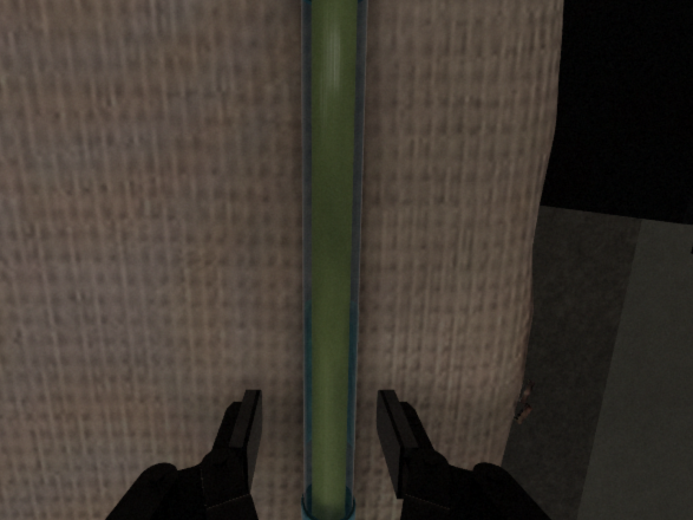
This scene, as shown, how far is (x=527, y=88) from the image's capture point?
17.7 cm

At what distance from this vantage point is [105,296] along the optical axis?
0.172 metres

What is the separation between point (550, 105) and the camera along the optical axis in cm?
18.2

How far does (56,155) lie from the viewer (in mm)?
153

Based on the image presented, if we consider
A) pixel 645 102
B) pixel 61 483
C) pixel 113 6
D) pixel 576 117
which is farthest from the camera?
pixel 576 117

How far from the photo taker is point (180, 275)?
0.175 metres

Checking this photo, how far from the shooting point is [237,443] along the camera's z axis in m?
0.123

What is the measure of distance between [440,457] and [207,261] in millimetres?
133

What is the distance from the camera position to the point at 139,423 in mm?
192

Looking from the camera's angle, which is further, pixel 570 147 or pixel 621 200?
pixel 570 147

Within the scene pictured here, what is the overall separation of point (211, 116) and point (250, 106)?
0.019 meters

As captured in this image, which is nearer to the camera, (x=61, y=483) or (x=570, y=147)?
(x=61, y=483)

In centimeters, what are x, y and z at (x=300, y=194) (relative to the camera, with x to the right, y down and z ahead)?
(-2.4, -3.3, 17.4)

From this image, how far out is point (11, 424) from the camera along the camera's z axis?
182 mm

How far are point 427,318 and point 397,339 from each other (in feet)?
0.067

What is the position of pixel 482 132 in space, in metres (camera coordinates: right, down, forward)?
(0.065, -0.062, 0.179)

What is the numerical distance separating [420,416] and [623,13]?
289mm

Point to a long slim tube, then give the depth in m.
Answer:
(333, 189), 0.147 m
